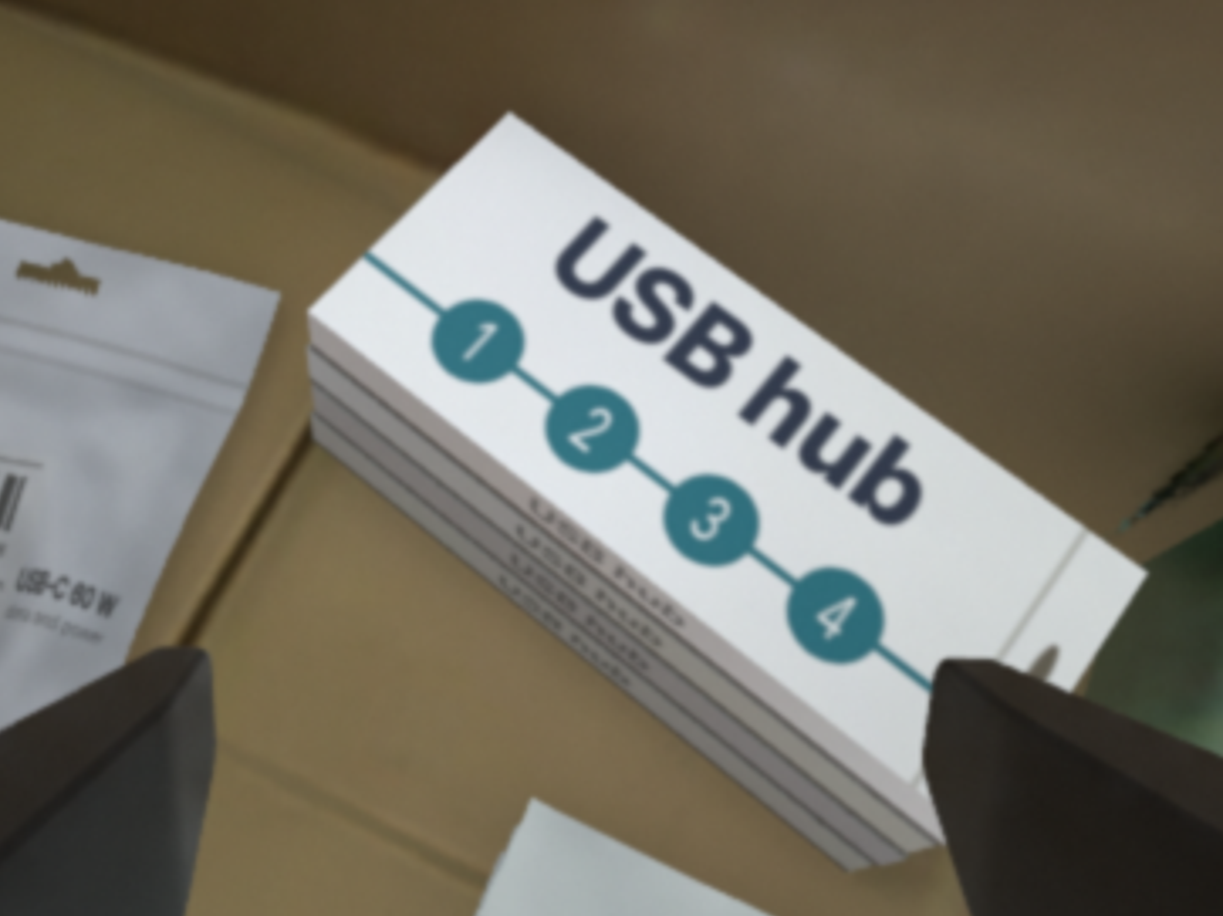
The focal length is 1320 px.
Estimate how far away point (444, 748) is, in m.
0.319
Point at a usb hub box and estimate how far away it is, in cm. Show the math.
Location: (839, 785)
Edges: (307, 360), (918, 847)
Apparent size = sqrt((918 - 307)^2 + (847 - 360)^2) = 781 px
Actual size ≈ 16.7 cm
Distance from the camera = focal length * actual size / apparent size = 1320 * 16.7 / 781 = 28.2 cm
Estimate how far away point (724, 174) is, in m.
0.293
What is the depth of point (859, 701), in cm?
25.5
